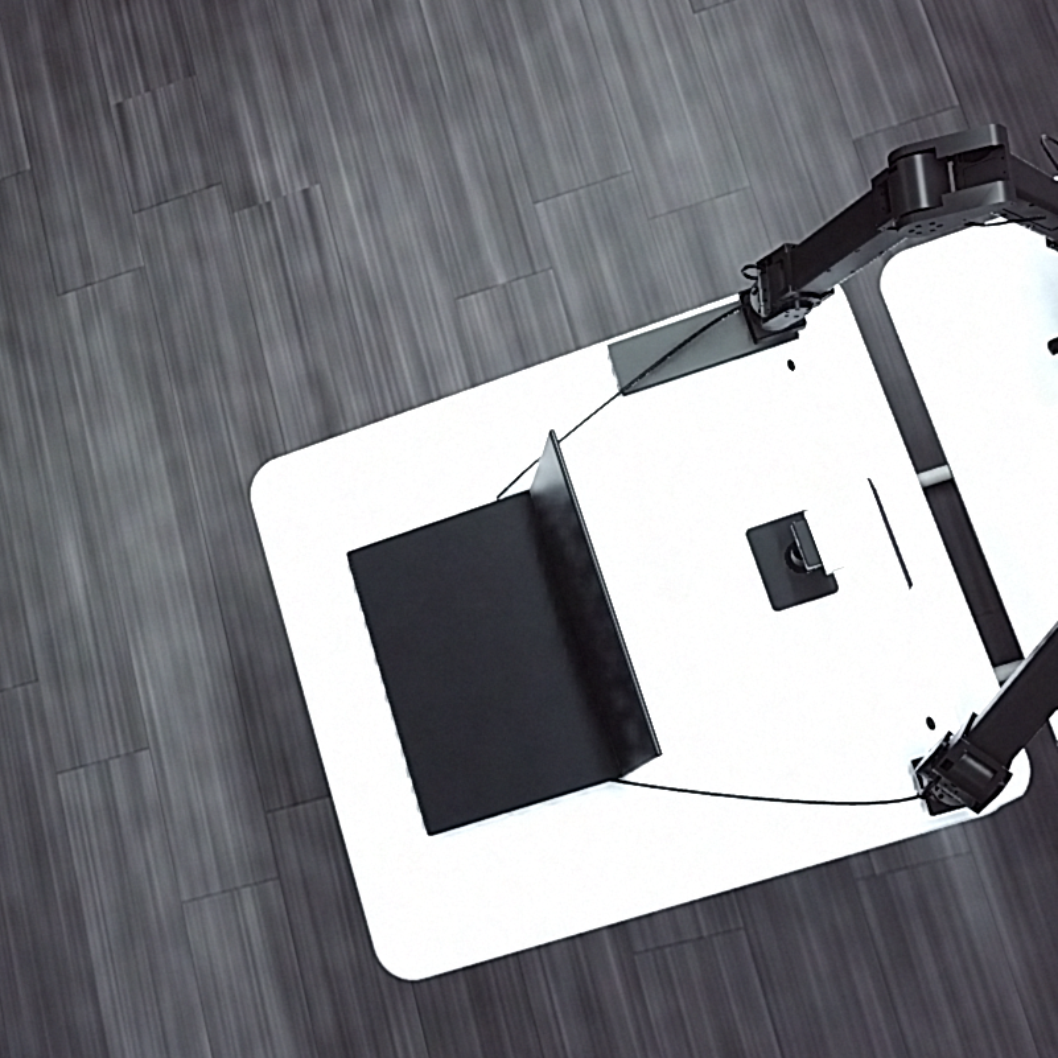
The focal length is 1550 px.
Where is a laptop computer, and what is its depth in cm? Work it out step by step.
Location: (502, 674)
Endpoints: (452, 515), (547, 801)
Apparent span = √((547 − 452)² + (801 − 515)²) = 301 px
Physical span ≈ 37.9 cm
Depth = focal length × physical span / apparent span = 1550 × 37.9 / 301 = 195.2 cm
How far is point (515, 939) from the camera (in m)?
1.895
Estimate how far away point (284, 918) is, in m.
2.726
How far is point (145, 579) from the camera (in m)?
2.911
